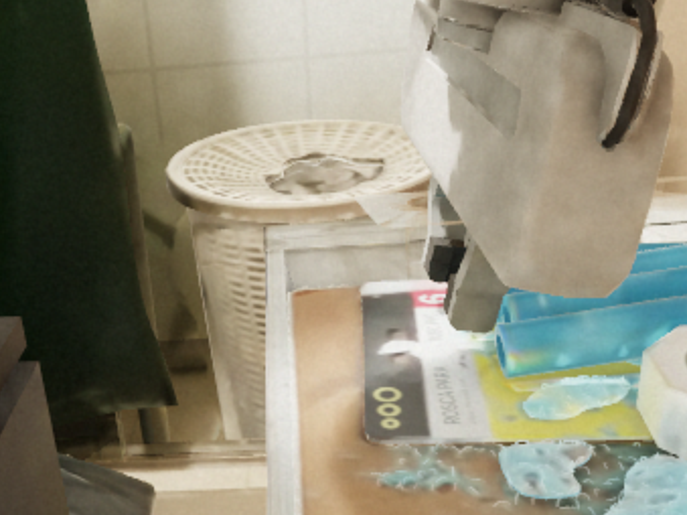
<question>In this picture, how far from the camera is the spot at [600, 453]?
1. 0.098 m 2. 0.544 m 3. 0.174 m 4. 0.308 m</question>
<answer>4</answer>
<question>Tell me how much more distant the spot at [388, 343] is than the spot at [617, 509].
1. 0.214 m 2. 0.103 m</question>
<answer>2</answer>
<question>Depth to the spot at [268, 80], please.
1. 2.779 m 2. 1.712 m</question>
<answer>2</answer>
<question>Of the spot at [294, 169] and the spot at [130, 242], which is a longer way from the camera?
1. the spot at [294, 169] 2. the spot at [130, 242]</question>
<answer>1</answer>
<question>So how far away from us is the spot at [394, 246] in this picture?
1. 0.874 m 2. 1.586 m 3. 0.482 m</question>
<answer>3</answer>
<question>Next, the distance between the spot at [388, 343] and the spot at [268, 80].
1. 2.267 m 2. 1.401 m</question>
<answer>2</answer>
<question>I need the actual distance from the spot at [617, 509] to the spot at [294, 169], not the on-screen one.
1. 0.535 m 2. 1.123 m 3. 2.354 m 4. 4.938 m</question>
<answer>2</answer>
